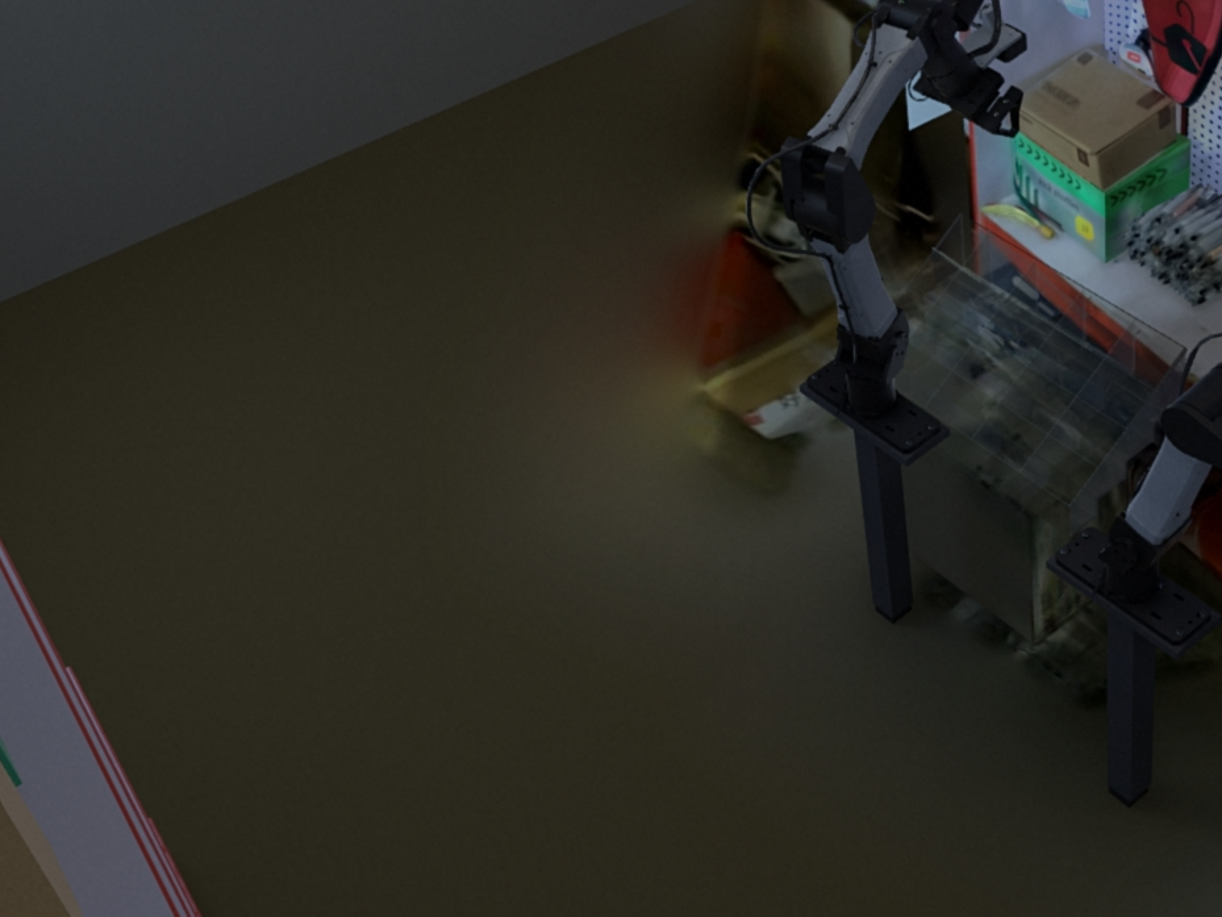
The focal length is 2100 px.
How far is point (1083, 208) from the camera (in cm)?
297.4
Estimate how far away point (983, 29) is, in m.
2.67
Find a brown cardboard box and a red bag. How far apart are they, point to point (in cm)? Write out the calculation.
Brown cardboard box: pixel (1114, 132), depth ≈ 288.2 cm
Red bag: pixel (1183, 54), depth ≈ 285.0 cm
Offset in the image plane ≈ 13.5 cm
Depth offset = 288.2 - 285.0 = 3.2 cm
Distance = √(offset in the image plane² + depth offset²) = √(13.5² + 3.2²) = 13.9 cm
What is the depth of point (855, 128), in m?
2.46
